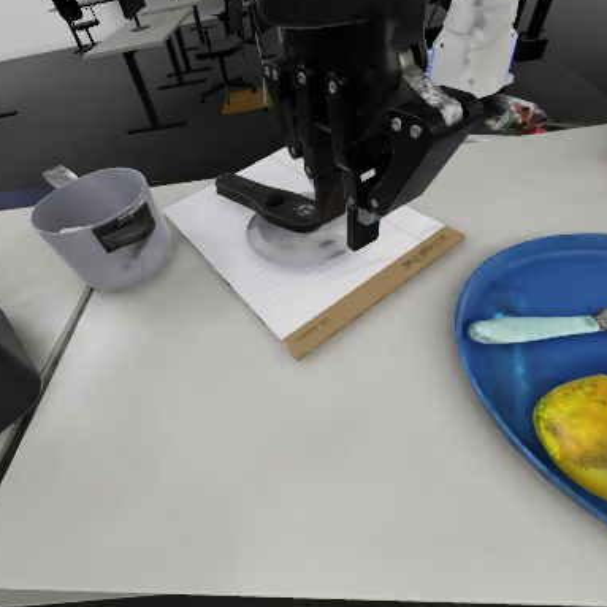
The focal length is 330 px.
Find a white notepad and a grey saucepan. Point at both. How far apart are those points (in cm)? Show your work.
White notepad: pixel (406, 238), depth: about 34.0 cm
Grey saucepan: pixel (132, 252), depth: about 34.0 cm
Gap in the image plane: about 28.3 cm
Depth gap = 34.0 - 34.0 = 0.0 cm
Distance = sqrt(gap in the image plane^2 + depth gap^2) = sqrt(28.3^2 + 0.0^2) = 28.3 cm
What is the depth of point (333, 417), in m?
0.242
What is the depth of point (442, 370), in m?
0.252
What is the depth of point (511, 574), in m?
0.175
